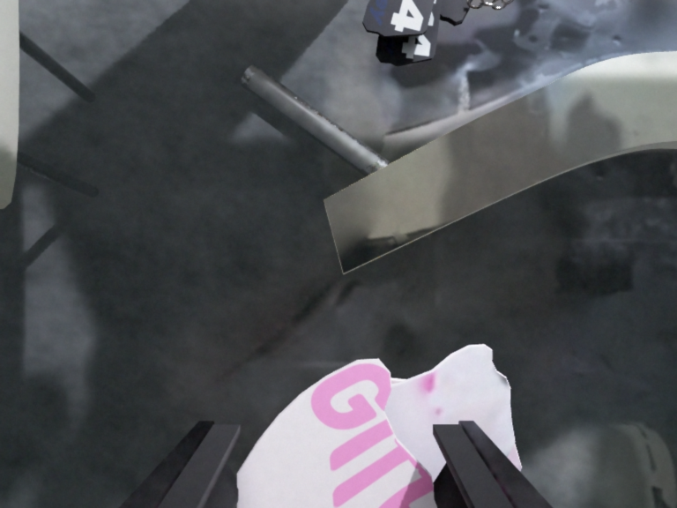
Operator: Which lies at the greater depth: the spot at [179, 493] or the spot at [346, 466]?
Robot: The spot at [346, 466].
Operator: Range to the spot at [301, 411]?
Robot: 13.2 cm.
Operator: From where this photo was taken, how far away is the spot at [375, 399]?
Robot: 13.3 cm.
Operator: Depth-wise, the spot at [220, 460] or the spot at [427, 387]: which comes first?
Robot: The spot at [220, 460].
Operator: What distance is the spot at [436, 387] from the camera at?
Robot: 16.8 cm.
